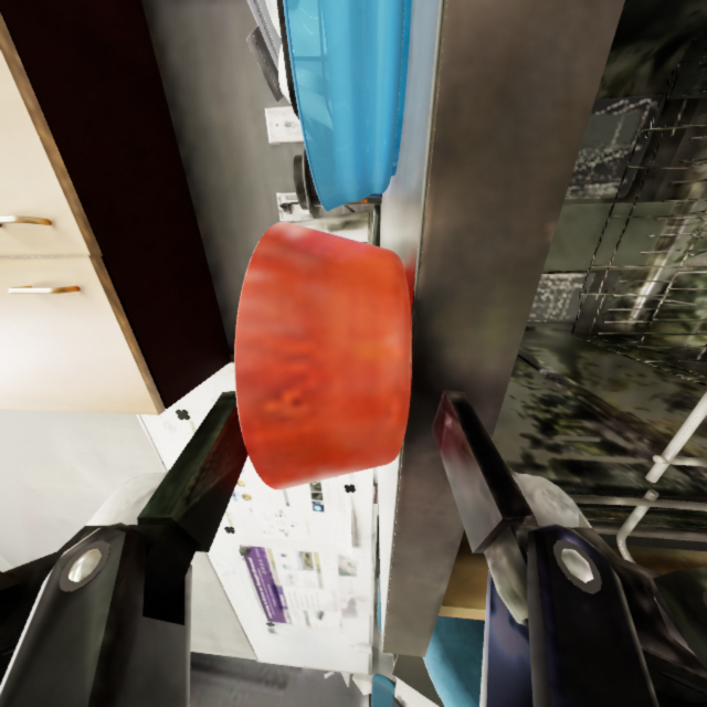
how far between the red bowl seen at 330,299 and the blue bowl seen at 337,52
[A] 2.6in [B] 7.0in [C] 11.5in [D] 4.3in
D

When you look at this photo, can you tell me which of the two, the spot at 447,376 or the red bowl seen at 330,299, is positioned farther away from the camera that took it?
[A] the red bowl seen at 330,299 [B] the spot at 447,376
B

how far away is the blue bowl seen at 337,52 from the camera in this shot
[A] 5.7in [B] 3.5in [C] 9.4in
B

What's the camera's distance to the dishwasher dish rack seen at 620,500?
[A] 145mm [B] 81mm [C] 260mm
A

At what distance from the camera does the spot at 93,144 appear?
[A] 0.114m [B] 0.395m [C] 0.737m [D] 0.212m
B

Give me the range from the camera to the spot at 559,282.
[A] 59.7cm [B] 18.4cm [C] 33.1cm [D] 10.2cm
A

